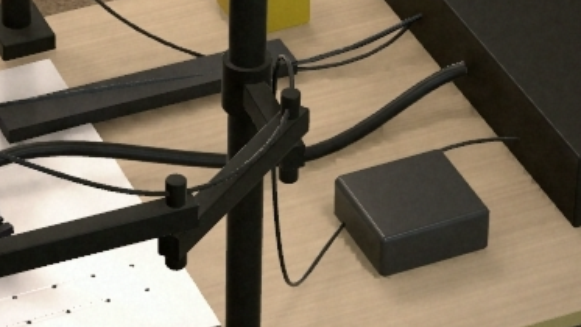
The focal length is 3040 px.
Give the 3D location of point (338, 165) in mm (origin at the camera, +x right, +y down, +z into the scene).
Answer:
(49, 2, 3099)

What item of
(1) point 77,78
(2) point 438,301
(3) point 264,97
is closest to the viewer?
(3) point 264,97

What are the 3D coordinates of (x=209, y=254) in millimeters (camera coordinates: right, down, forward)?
(-80, 90, 2985)

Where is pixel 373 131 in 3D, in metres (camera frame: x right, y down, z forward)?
(0.085, -0.033, 3.133)

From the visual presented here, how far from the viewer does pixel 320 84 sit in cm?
321.1

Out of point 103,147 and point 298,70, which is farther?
point 298,70

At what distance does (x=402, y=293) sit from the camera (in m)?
2.94

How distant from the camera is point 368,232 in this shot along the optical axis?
2951 mm

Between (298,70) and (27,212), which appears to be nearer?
(27,212)

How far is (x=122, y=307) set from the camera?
2.90 meters

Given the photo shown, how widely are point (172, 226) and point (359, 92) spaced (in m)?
0.83

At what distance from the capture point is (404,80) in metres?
3.22

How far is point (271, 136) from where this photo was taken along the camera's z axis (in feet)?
8.19

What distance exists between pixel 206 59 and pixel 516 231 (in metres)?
0.41

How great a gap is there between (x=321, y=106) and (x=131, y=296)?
1.218 ft

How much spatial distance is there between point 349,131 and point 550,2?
0.26 meters

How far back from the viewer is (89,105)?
3138 millimetres

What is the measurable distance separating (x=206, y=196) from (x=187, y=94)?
0.74 m

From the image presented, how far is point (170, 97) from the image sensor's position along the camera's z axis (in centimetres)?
316.6

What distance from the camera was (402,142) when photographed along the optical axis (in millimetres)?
3131

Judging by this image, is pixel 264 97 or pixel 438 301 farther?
pixel 438 301

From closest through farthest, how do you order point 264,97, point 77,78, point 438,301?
point 264,97 → point 438,301 → point 77,78

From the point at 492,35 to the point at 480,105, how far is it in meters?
0.08
